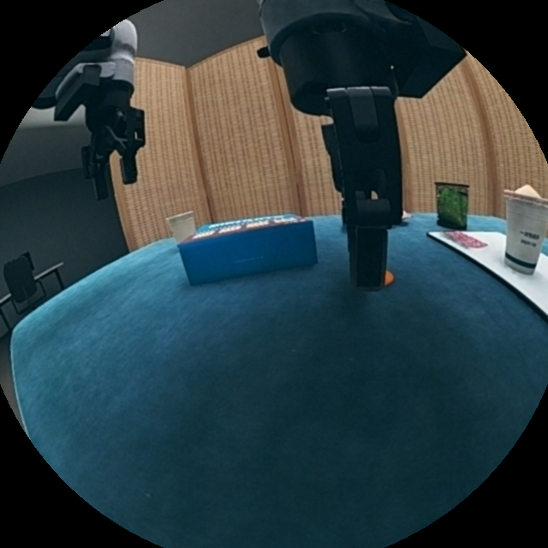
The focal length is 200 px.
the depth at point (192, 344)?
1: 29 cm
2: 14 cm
2
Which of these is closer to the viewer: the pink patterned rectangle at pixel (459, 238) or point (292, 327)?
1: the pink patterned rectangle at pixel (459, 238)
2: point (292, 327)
2
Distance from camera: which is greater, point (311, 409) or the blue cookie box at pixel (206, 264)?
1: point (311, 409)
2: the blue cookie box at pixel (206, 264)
2
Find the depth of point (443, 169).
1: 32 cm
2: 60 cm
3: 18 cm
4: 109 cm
2
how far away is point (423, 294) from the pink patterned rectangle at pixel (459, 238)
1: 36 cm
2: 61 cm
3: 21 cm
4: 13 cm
3
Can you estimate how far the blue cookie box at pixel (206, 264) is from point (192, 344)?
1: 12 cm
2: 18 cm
1
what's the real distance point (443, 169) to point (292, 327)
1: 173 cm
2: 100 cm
2
